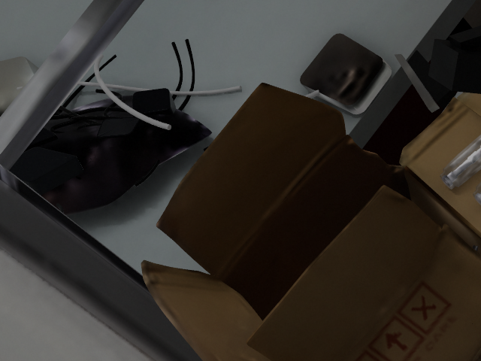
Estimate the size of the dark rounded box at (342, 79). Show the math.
True span: about 5.1 cm
Endpoints: (327, 101), (366, 48)
Apparent span = sqrt((366 - 327)^2 + (101 - 48)^2) = 66 px
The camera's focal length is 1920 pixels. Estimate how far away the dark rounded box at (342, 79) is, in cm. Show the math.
Depth = focal length * true span / apparent span = 1920 * 5.1 / 66 = 148.4 cm
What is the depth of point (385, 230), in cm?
120.6
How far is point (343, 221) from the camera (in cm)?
136.8
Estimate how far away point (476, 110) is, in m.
1.353
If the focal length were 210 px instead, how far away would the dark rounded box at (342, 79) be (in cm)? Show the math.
Depth = focal length * true span / apparent span = 210 * 5.1 / 66 = 16.2 cm
